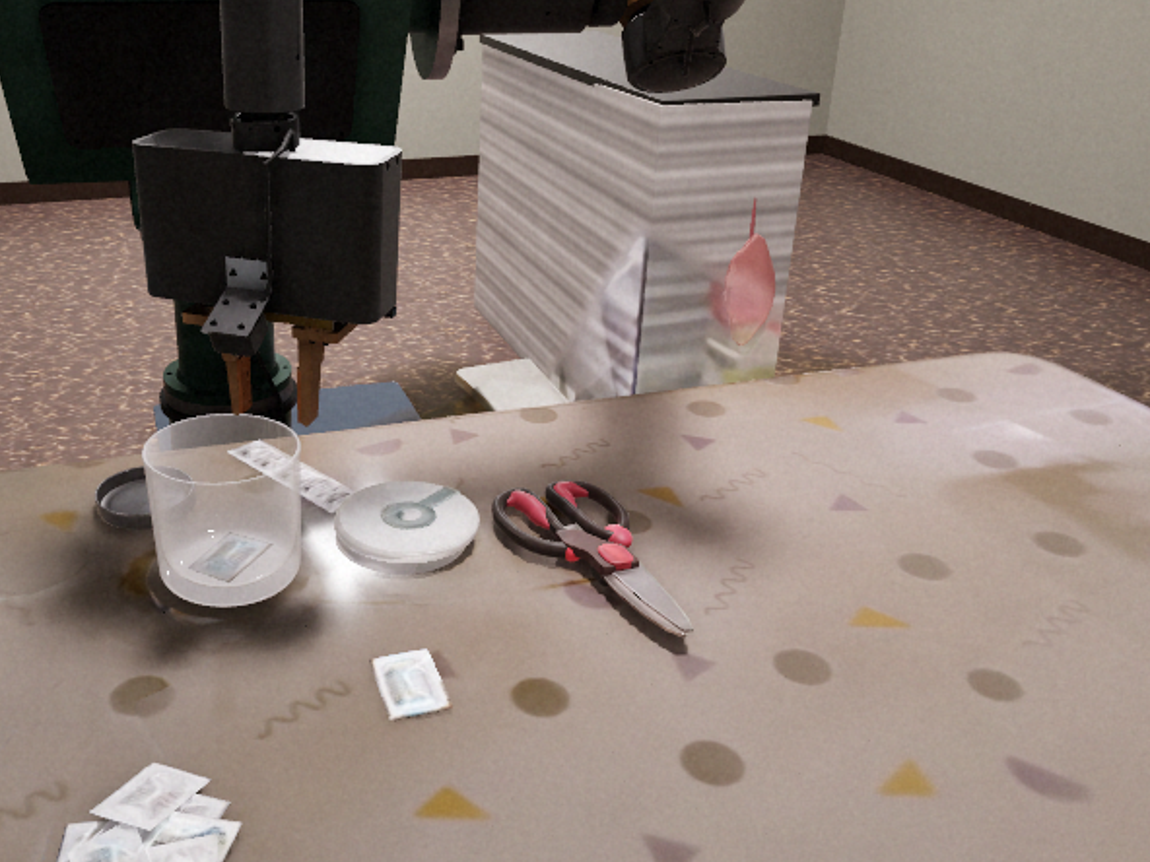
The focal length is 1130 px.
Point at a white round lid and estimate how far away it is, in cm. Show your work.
Pixel: (418, 534)
Edge pixels: (334, 528), (477, 528)
Size in pixels = 477 − 334 = 143 px
True size ≈ 9.7 cm
Distance = focal length × true size / size in pixels = 1130 × 9.7 / 143 = 76.7 cm
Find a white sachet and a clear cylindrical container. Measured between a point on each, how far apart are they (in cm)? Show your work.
White sachet: at (416, 684), depth ≈ 63.2 cm
Clear cylindrical container: at (228, 517), depth ≈ 67.4 cm
Offset in the image plane ≈ 14.3 cm
Depth offset = 67.4 − 63.2 = 4.2 cm
Straight-line distance = √(offset in the image plane² + depth offset²) = √(14.3² + 4.2²) = 14.9 cm
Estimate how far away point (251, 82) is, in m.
0.572
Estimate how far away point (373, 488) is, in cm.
81.2
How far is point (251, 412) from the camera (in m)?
1.147
